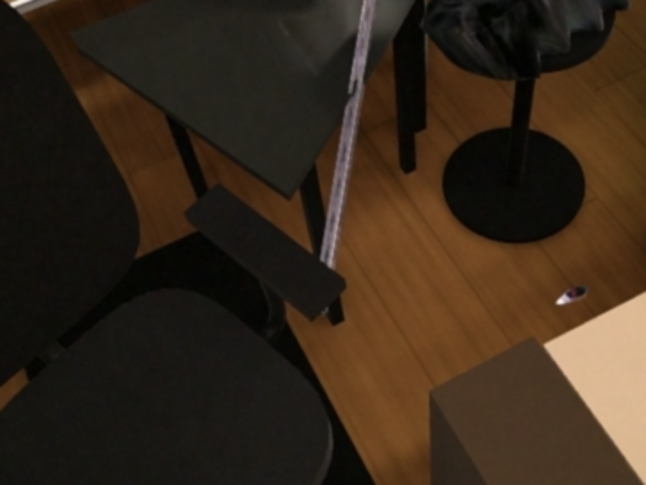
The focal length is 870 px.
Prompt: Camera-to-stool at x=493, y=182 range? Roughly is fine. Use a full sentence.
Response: The camera sees the stool at x=493, y=182 at a depth of 2.1 m.

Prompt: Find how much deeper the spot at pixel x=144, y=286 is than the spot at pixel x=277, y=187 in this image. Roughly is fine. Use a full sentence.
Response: Taking the spot at pixel x=277, y=187 as the reference, the spot at pixel x=144, y=286 is farther away by 0.7 m.

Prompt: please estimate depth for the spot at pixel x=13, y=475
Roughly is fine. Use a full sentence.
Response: Seen from the camera, the spot at pixel x=13, y=475 lies at a depth of 1.3 m.

